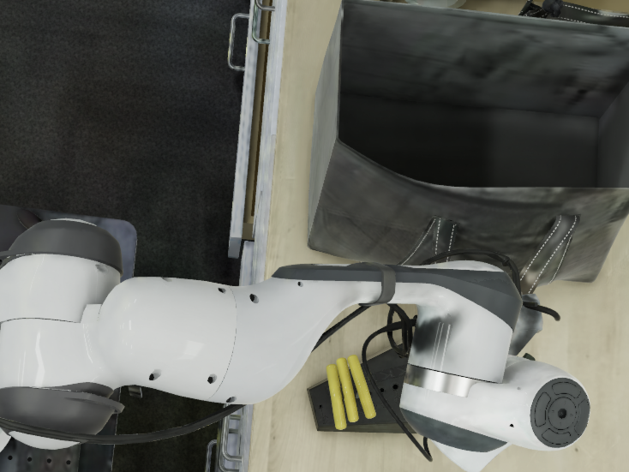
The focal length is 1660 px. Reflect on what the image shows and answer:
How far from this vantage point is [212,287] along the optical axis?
152.5 cm

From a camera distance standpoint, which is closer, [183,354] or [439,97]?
[183,354]

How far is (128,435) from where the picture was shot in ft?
4.987

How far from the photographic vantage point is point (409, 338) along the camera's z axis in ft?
5.476

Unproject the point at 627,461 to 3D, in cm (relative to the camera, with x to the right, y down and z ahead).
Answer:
(40.4, 29.1, 213.0)

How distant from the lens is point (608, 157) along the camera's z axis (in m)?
2.157

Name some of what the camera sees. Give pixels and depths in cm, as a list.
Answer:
- dark grey storage bin (409, 103): 222.2 cm

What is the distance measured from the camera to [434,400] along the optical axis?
1.607m

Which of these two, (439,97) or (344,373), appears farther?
(439,97)

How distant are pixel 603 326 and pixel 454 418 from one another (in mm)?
622

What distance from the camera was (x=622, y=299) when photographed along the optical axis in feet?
7.170

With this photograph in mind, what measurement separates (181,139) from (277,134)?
36.68 inches

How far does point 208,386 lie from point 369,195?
50.5 cm

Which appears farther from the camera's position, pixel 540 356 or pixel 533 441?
pixel 540 356

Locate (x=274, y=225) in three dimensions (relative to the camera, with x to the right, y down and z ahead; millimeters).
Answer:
(-52, -13, 2172)

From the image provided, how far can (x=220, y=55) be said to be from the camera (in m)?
3.164

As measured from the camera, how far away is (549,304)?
85.64 inches

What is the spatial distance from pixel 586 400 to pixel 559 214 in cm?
36.3
